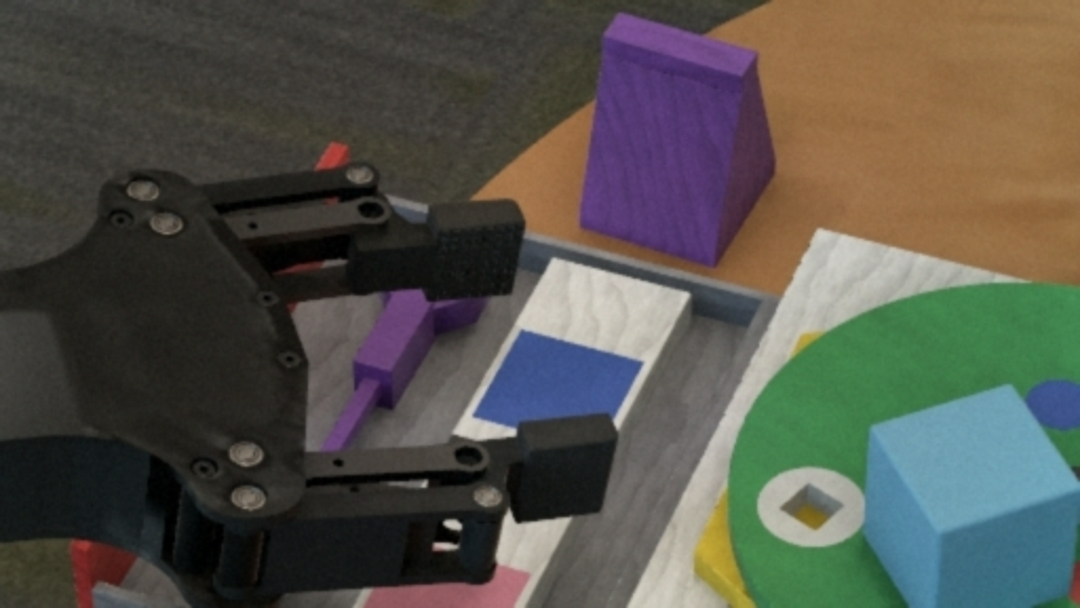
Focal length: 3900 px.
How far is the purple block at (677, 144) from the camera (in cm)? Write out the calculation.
Physical span: about 5.5 cm
Opposite edges: (648, 248), (708, 38)
Apparent span = sqrt((708 - 648)^2 + (248 - 38)^2) = 218 px
Depth = focal length * physical span / apparent span = 3900 * 5.5 / 218 = 98.4 cm
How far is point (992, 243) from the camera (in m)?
0.944
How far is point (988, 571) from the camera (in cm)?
71.9
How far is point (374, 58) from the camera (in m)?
2.204
